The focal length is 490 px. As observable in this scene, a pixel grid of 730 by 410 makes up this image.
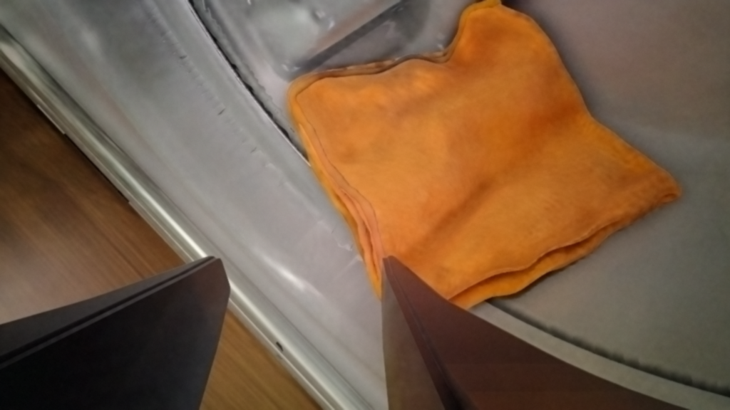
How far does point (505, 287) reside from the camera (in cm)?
14.1

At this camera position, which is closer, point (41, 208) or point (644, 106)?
point (644, 106)

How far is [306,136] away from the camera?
164 mm

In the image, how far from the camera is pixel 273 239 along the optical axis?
17.8 cm

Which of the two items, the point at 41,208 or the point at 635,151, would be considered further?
the point at 41,208

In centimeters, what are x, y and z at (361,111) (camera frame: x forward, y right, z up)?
(16.4, -0.1, 3.1)

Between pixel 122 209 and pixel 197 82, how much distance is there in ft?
0.358

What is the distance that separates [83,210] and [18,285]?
4.4 centimetres

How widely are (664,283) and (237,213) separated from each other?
135 mm

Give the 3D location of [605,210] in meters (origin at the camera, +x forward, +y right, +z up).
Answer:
(0.146, 0.071, -0.002)

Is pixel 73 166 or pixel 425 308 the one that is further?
pixel 73 166

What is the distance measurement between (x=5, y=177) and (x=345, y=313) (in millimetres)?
194

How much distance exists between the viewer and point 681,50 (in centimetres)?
15.0

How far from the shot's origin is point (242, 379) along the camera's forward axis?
23.5 cm

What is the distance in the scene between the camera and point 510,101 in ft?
0.541

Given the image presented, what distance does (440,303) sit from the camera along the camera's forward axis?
0.207 ft

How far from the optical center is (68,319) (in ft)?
0.185
